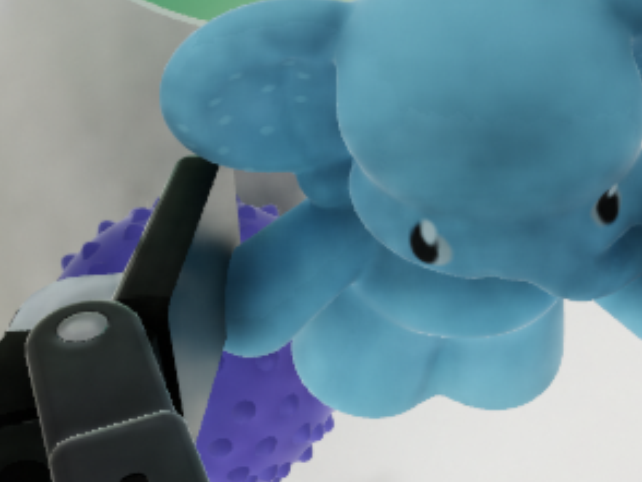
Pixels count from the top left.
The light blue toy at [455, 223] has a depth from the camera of 14.2 centimetres.
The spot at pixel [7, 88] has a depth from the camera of 39.7 centimetres.
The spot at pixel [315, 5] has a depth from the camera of 13.9 centimetres.
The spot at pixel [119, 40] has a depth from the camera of 36.1 centimetres.
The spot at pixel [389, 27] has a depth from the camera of 13.3 centimetres.
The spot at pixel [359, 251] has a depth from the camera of 16.6 centimetres.
